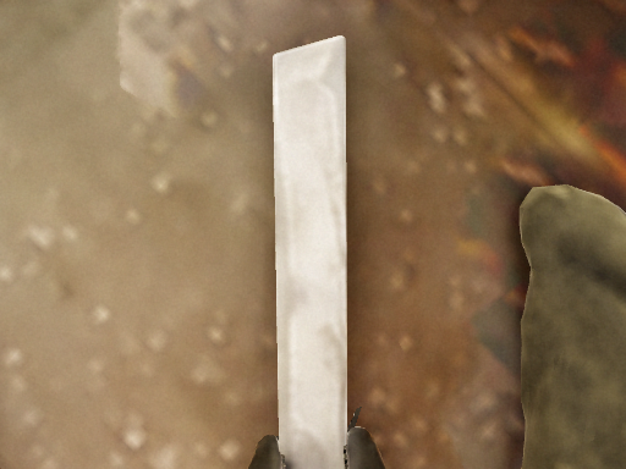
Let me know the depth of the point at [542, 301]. 4 inches
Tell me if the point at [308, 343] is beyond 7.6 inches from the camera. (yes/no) no
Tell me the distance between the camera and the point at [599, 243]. 4 inches
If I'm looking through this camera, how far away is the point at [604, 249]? 4 inches
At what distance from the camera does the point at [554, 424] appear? 4 inches
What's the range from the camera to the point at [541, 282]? 4 inches
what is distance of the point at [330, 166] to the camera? 4 inches
